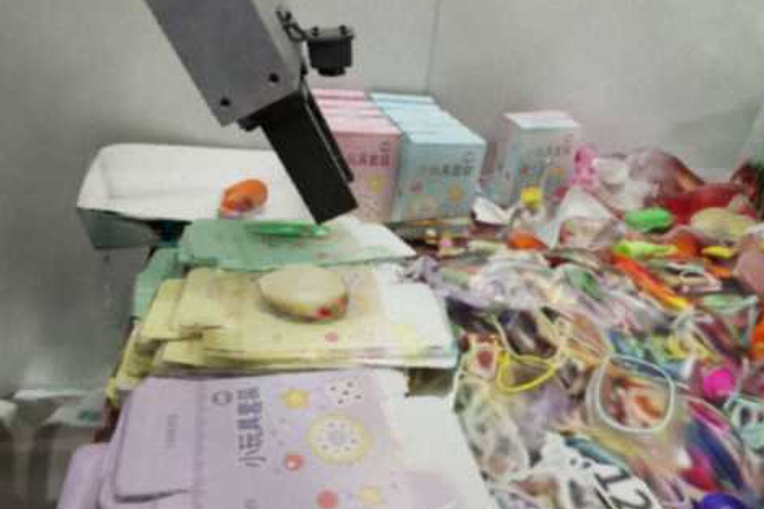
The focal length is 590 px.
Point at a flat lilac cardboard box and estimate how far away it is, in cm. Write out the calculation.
Location: (330, 457)
Edge pixels: (114, 468), (462, 440)
Size in the image = sqrt((462 - 114)^2 + (468 - 440)^2) = 349 px
Real size: about 14.8 cm
Distance from the camera = focal length * real size / size in the image = 590 * 14.8 / 349 = 25.0 cm
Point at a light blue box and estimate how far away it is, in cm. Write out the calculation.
Location: (524, 168)
Edge pixels: (506, 156), (572, 169)
Size in the image = sqrt((572 - 506)^2 + (169 - 156)^2) = 67 px
Real size: about 6.8 cm
Distance from the camera = focal length * real size / size in the image = 590 * 6.8 / 67 = 59.9 cm
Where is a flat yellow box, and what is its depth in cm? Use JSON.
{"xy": [382, 315], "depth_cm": 33.5}
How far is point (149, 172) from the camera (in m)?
0.591
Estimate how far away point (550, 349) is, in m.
0.326
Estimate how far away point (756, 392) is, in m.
0.317
